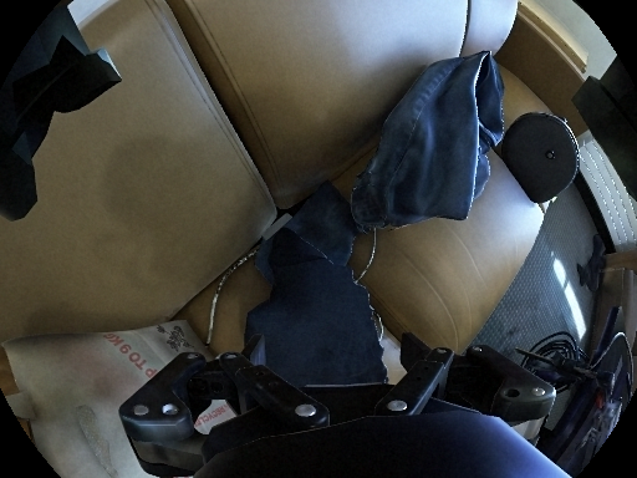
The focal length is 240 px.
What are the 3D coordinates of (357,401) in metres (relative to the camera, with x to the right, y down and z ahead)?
(0.013, 0.053, 0.067)

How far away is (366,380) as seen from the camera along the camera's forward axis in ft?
1.160

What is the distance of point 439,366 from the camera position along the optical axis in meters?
0.074

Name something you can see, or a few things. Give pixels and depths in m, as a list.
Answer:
- black zippered case (554, 159): 0.380 m
- denim trousers (459, 100): 0.272 m

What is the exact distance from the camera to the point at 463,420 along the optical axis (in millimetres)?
23

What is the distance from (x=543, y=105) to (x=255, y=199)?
1.167 meters

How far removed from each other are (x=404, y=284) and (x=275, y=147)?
0.334 m

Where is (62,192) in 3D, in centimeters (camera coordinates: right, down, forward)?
(-22.3, -4.1, 12.3)

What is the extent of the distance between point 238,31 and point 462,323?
58.8 cm

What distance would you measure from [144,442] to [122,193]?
21.5cm

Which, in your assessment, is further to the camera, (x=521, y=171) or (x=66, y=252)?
(x=521, y=171)

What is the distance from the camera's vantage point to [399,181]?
0.328 meters

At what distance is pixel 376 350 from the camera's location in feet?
1.241

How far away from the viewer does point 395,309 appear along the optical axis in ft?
1.463

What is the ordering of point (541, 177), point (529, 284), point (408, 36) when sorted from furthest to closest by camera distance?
point (529, 284), point (541, 177), point (408, 36)

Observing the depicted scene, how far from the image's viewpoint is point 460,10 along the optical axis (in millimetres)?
279

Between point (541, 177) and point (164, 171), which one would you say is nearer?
point (164, 171)

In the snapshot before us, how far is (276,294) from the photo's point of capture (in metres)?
0.364
